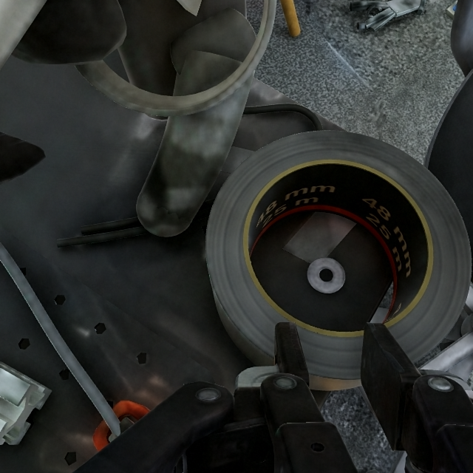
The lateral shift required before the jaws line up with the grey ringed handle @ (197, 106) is 0.047 meters to the left.
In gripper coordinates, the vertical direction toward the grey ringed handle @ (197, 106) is up.
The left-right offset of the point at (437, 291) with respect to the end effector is 0.050 meters to the right.
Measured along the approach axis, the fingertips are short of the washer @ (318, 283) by 0.090 meters.
